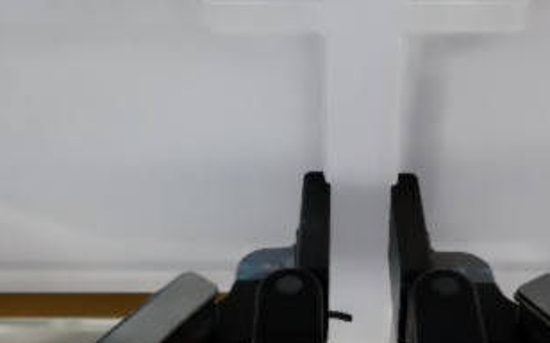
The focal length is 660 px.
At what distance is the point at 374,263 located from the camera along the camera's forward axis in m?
0.165

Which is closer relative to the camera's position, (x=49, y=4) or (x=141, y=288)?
(x=49, y=4)

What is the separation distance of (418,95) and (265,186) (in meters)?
0.044

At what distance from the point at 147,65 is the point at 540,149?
0.306ft

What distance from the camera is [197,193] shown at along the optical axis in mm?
167

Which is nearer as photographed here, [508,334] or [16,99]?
[508,334]

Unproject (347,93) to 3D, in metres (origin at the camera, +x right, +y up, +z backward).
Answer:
(0.015, 0.017, -0.139)

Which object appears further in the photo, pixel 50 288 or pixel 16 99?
pixel 50 288

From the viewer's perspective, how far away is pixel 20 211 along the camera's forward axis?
17.5 cm

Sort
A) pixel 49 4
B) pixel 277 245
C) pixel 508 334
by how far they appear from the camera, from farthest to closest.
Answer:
pixel 277 245, pixel 49 4, pixel 508 334

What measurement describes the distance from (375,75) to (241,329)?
58 millimetres

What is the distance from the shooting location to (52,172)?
0.167 meters

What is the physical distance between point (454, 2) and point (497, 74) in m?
0.024

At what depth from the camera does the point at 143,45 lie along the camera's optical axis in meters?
0.146

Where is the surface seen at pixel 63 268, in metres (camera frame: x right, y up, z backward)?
(-0.056, -0.026, -0.181)

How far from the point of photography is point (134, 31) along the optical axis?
0.473 feet

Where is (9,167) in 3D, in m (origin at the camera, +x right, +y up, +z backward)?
(-0.064, 0.001, -0.167)

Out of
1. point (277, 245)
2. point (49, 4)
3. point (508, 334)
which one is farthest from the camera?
point (277, 245)

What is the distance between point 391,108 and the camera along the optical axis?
0.458 feet

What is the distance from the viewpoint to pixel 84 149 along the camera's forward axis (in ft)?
0.533

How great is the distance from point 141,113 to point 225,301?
0.052 meters

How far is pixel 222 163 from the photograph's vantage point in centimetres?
16.1
